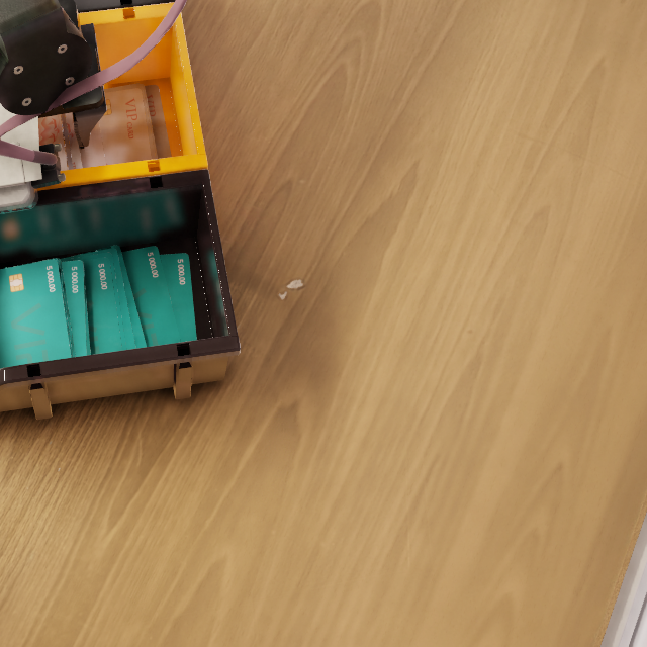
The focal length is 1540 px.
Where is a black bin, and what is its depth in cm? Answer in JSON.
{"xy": [62, 216], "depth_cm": 95.2}
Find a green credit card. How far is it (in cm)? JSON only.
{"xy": [75, 275], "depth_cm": 98.5}
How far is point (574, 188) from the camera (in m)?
1.043
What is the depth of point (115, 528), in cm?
94.3
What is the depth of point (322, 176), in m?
1.038
